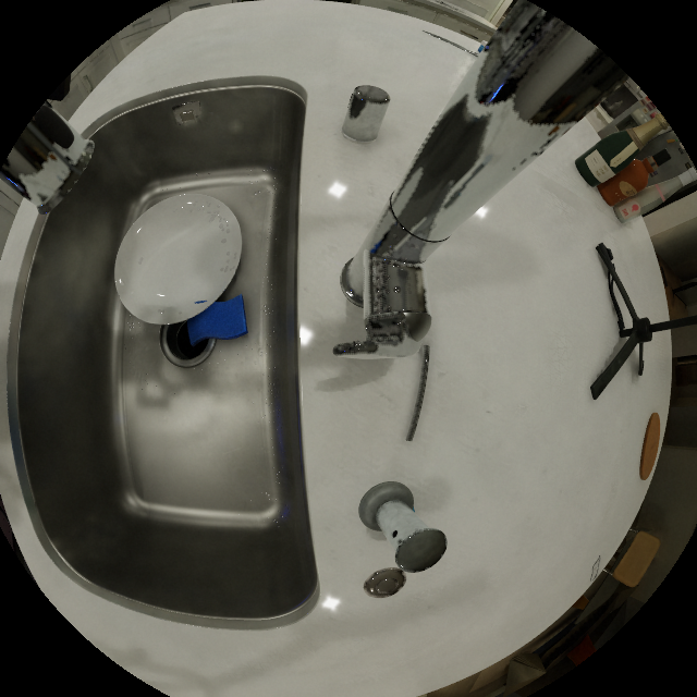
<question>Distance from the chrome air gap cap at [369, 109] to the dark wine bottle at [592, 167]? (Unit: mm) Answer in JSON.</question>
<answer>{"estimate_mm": 596}</answer>
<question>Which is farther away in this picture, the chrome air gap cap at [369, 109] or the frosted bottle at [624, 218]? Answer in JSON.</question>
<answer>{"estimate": "frosted bottle"}</answer>
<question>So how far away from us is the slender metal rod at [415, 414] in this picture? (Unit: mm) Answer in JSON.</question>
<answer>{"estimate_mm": 225}</answer>
